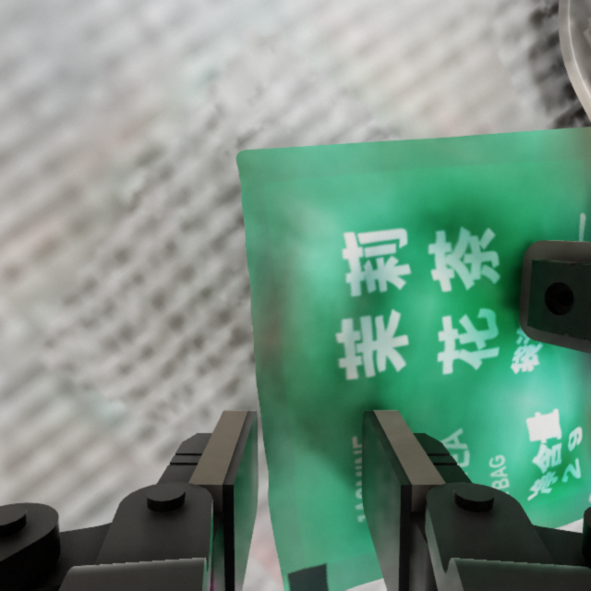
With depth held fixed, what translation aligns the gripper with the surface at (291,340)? Shift 0.4 cm to the left and 2.5 cm up.
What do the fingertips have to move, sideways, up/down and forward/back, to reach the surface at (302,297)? Approximately 0.2 cm to the left, 3.4 cm up and 0.8 cm forward.
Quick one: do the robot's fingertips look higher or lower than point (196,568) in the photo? In the photo, the robot's fingertips appear higher than point (196,568).
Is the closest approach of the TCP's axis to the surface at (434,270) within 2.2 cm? nope
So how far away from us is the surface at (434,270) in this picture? I'd say 12.0 cm.
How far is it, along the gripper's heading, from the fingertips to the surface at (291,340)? Something like 0.8 cm.
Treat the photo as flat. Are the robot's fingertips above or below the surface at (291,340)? In the photo, the robot's fingertips are below the surface at (291,340).
